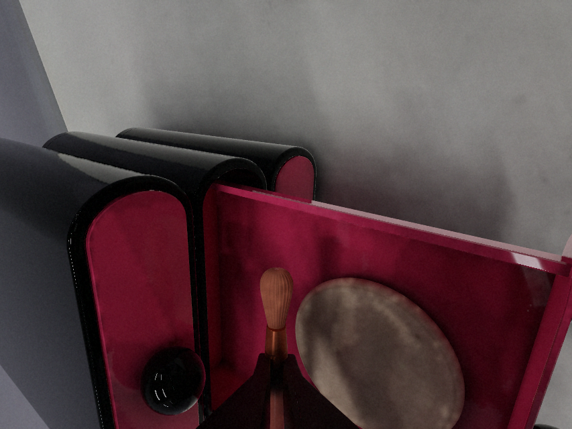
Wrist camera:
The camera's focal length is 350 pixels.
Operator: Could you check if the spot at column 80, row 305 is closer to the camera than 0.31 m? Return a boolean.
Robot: true
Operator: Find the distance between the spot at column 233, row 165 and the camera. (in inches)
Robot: 8
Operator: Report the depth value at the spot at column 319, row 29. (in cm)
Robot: 24
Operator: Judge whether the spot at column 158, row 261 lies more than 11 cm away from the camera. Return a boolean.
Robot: true
